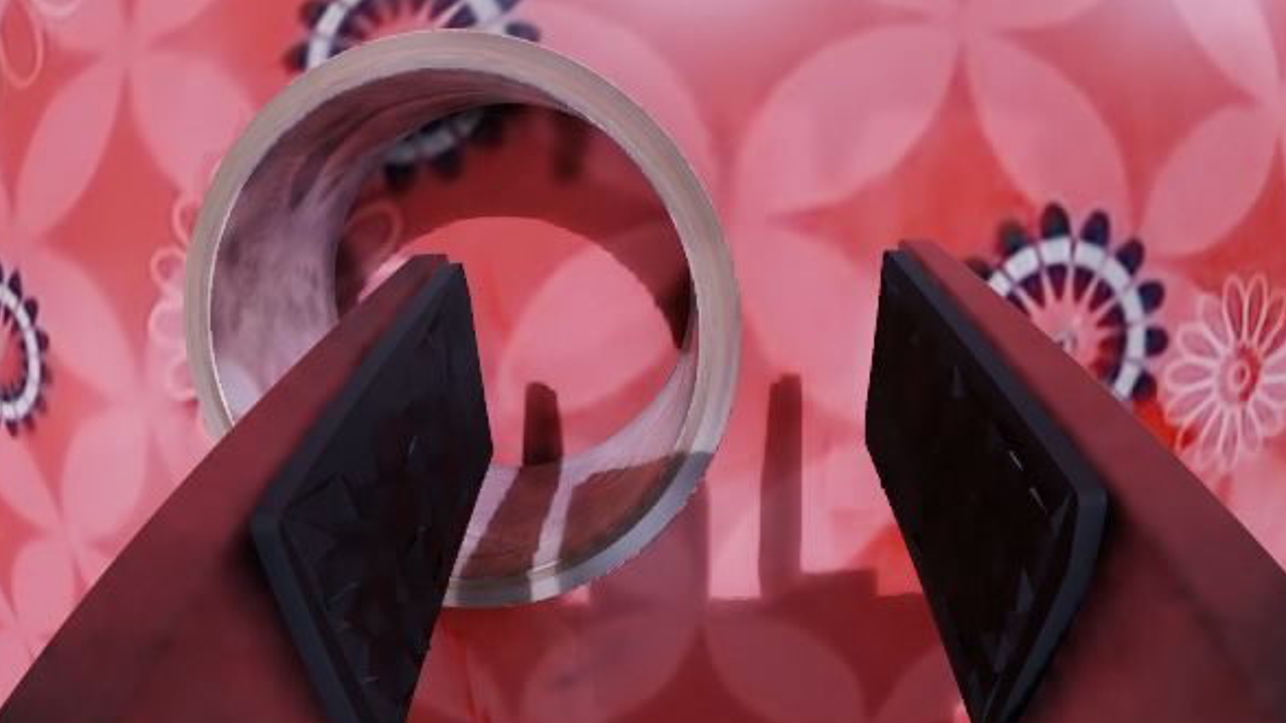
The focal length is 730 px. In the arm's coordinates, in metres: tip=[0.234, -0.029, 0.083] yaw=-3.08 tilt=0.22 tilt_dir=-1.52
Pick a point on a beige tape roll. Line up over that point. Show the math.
Beige tape roll: at (360, 95)
Spot straight below the gripper: (674, 275)
Offset right in the image ≈ -0.044 m
Offset up in the image ≈ 0.035 m
Image right, in the arm's axes = (cos(yaw), sin(yaw)) = (cos(-3.08), sin(-3.08)) = (-0.998, -0.062)
Image up, in the arm's axes = (-sin(yaw), cos(yaw)) = (0.062, -0.998)
Move = offset right · image right + offset up · image up = -0.044 · (-0.998, -0.062) + 0.035 · (0.062, -0.998) = (0.046, -0.032) m
Target = tip + move = (0.234, -0.029) + (0.046, -0.032) = (0.280, -0.061) m
Length of the move = √(0.046² + (-0.032)²) = 0.056 m
Lined up to begin with (within 0.02 m)? 0.056 ≥ 0.02, so no
